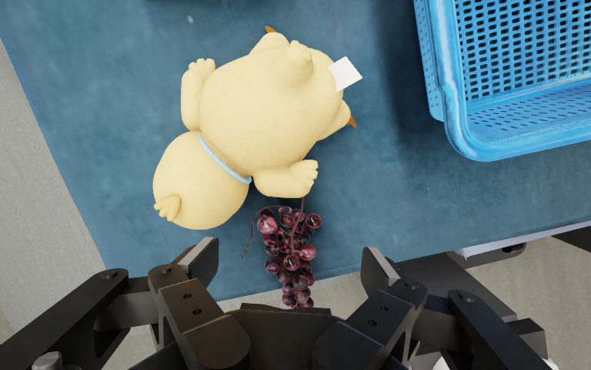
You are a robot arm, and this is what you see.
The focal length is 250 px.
Operator: Is the blue basket seen at (502, 122) nearer the camera than the point at (95, 361), or is it the reverse?
Robot: The point at (95, 361)
Operator: Is the point at (59, 102) nearer the camera than the yellow plush toy seen at (226, 122), or is it the reverse?
Robot: The yellow plush toy seen at (226, 122)
Operator: Is the point at (108, 209) nearer the camera than the point at (177, 181), or is it the reverse?
Robot: The point at (177, 181)
